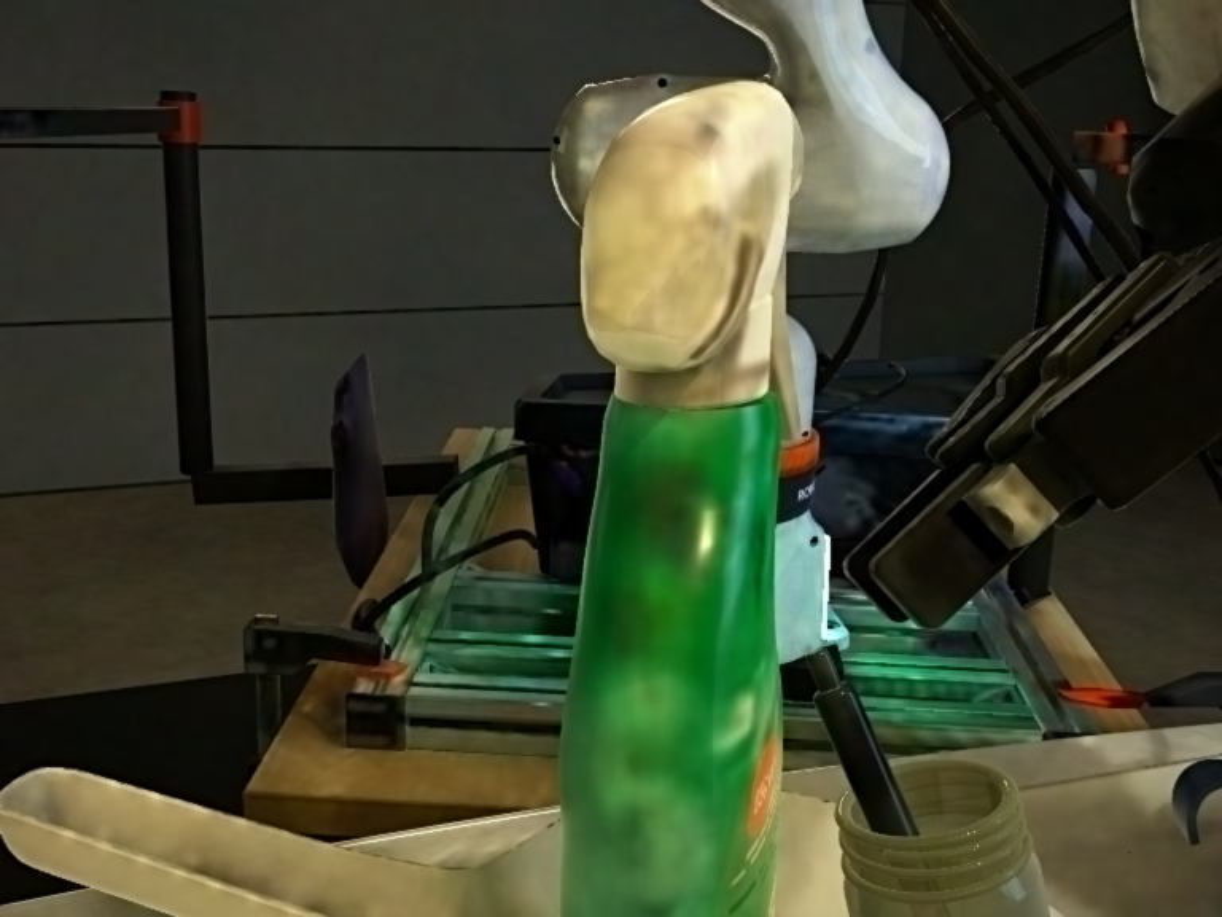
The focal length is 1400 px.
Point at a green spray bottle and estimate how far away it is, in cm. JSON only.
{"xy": [689, 604], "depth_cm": 27.5}
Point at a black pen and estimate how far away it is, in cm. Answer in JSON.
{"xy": [872, 780], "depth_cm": 32.9}
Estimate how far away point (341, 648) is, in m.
0.96
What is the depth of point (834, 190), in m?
0.86
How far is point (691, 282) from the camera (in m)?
0.26
